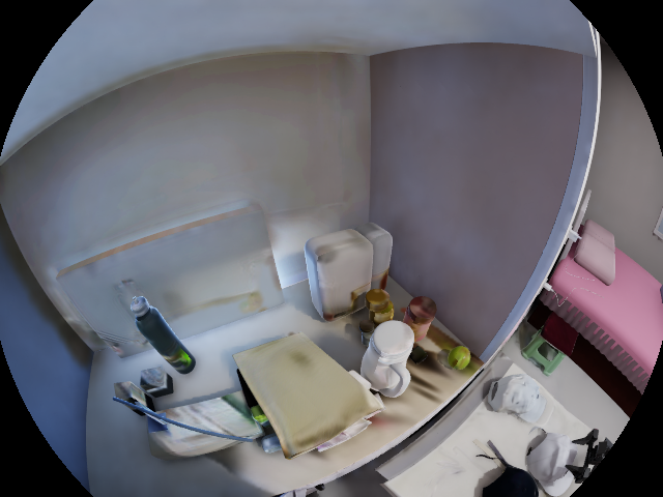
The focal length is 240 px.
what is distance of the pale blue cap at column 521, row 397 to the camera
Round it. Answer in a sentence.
Seen from the camera, the pale blue cap at column 521, row 397 lies at a depth of 50 centimetres.
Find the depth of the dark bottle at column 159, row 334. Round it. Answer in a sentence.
In this image, the depth of the dark bottle at column 159, row 334 is roughly 30 centimetres.
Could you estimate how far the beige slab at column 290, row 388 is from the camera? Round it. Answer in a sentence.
The beige slab at column 290, row 388 has a depth from the camera of 30 centimetres.
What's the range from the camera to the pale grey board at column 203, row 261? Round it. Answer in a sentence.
The camera's distance to the pale grey board at column 203, row 261 comes out to 39 centimetres.
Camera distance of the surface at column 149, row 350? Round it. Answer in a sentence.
The camera's distance to the surface at column 149, row 350 comes out to 40 centimetres.
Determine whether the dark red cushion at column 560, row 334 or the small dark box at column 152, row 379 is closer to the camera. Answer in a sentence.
Between the dark red cushion at column 560, row 334 and the small dark box at column 152, row 379, the one more in the foreground is the small dark box.
